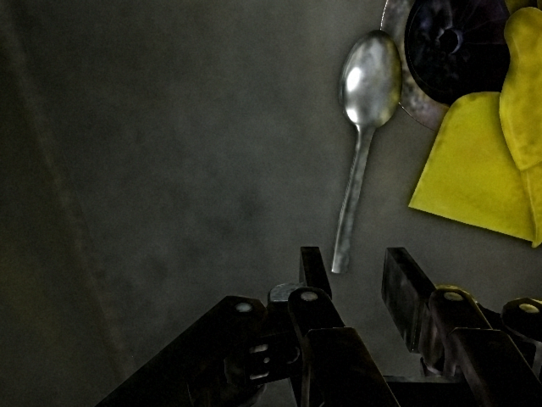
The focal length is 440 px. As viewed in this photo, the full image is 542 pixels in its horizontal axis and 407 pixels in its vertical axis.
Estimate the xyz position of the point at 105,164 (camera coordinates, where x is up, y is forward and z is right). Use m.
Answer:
(0.024, 0.274, -0.102)

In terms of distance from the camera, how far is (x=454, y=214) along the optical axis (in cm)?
29.2

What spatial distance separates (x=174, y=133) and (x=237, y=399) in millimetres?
190

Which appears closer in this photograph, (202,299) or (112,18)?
(112,18)

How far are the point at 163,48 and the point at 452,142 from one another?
0.188 meters

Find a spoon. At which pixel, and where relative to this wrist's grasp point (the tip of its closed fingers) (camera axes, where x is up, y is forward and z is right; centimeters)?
[379,84], offset (9.7, 9.5, 3.5)

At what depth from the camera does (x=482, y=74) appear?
308mm

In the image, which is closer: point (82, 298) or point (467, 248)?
point (82, 298)

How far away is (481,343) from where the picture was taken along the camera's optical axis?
95 mm

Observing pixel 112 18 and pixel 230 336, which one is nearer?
pixel 230 336

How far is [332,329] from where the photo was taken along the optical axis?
10.0 centimetres

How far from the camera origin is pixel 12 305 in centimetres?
21.7

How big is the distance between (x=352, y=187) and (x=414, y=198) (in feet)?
0.138

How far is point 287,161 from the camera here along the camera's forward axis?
0.932 ft

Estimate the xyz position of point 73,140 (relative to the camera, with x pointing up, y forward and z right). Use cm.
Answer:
(3.8, 26.8, -12.0)

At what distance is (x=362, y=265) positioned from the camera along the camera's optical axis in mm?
306

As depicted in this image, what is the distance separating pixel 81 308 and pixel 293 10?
223mm

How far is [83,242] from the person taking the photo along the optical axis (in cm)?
28.4
